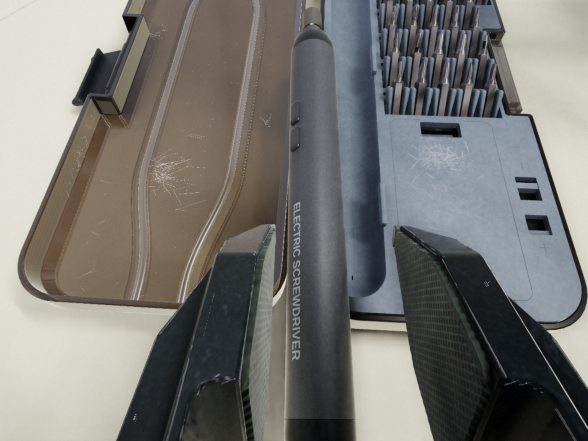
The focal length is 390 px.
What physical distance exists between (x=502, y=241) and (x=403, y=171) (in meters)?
0.038

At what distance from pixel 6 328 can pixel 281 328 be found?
0.089 metres

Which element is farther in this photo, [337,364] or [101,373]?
[101,373]

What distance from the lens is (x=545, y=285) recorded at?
11.2cm

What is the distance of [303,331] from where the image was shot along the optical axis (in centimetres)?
9.1

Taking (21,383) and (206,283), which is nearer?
(206,283)

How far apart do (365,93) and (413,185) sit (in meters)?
0.052

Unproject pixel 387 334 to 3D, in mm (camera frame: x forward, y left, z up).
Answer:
(123, -29, -36)

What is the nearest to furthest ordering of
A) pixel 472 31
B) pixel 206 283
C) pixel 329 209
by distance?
pixel 206 283 → pixel 329 209 → pixel 472 31

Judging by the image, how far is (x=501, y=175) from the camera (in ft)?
0.429

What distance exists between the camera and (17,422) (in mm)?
113

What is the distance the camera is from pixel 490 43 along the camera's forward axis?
0.164 m

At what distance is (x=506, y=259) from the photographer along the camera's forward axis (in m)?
0.116

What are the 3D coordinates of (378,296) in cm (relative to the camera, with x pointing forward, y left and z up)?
(11.1, -2.4, -2.2)

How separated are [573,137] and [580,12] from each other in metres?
0.089

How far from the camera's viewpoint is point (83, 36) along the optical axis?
0.643 ft

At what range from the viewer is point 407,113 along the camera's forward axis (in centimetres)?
15.1
